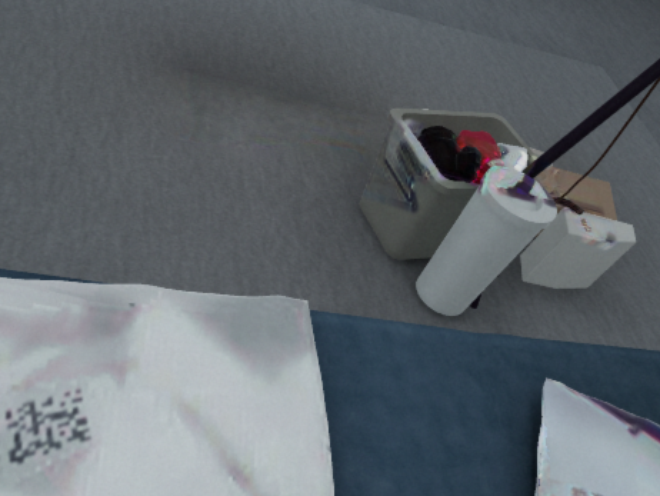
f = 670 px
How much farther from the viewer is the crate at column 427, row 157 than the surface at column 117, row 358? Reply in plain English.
It's 4.0 ft farther away.
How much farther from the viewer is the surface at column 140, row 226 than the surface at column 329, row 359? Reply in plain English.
It's 3.3 ft farther away.
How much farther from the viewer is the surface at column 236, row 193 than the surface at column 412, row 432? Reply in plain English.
It's 4.0 ft farther away.
